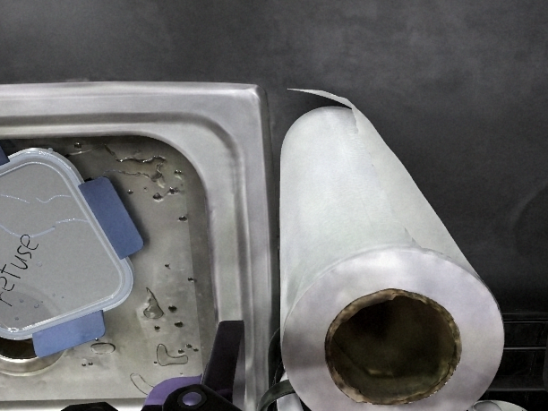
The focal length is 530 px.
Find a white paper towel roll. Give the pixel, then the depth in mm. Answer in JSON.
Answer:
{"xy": [389, 307], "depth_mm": 205}

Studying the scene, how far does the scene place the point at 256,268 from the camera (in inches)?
14.64

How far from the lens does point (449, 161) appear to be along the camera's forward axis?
348 millimetres

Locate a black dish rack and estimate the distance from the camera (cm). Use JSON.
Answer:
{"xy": [508, 381], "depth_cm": 26.4}

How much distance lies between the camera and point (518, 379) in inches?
10.42

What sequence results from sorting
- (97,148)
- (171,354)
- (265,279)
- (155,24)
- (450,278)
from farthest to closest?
(171,354) > (97,148) > (265,279) > (155,24) > (450,278)

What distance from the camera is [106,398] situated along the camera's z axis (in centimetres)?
58.1

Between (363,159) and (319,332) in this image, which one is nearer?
(319,332)

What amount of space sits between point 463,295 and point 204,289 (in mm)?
404

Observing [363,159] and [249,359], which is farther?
[249,359]

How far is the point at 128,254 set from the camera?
502 millimetres

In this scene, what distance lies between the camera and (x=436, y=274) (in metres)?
0.15

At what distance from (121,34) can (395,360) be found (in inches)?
9.77

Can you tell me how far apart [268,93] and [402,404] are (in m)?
0.22

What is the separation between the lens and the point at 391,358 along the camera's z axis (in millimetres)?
180

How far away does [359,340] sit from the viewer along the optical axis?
189 mm

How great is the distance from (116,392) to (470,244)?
1.352 ft

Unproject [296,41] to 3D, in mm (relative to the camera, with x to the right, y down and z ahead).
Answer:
(14, -99, 321)

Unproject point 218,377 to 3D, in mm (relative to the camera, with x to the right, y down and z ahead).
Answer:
(-12, 38, 118)
